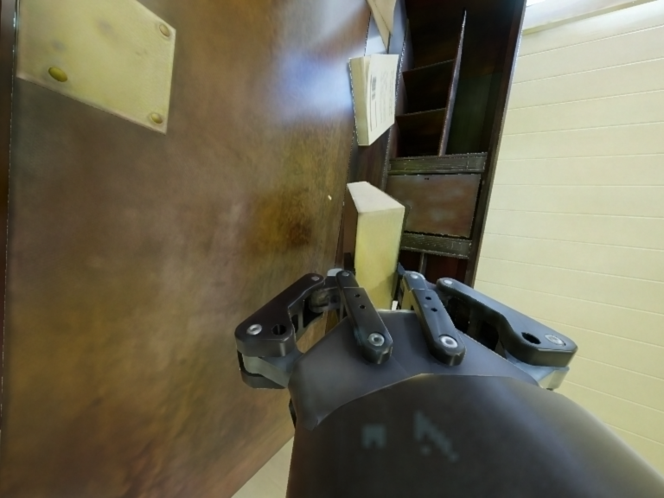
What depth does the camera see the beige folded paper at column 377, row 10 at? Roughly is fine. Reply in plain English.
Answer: 37 cm, roughly.
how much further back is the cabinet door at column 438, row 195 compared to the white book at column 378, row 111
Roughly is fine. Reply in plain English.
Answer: Approximately 12 cm.
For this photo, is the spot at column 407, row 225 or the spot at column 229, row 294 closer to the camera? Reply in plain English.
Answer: Going with the spot at column 229, row 294.
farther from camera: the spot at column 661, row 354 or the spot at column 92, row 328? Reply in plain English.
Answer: My answer is the spot at column 661, row 354.
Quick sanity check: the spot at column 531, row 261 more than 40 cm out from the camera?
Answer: yes
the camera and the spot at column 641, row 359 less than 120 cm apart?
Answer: yes
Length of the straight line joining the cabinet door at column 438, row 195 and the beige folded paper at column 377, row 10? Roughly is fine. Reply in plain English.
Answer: It comes to 39 cm.
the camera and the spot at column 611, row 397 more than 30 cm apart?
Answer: yes
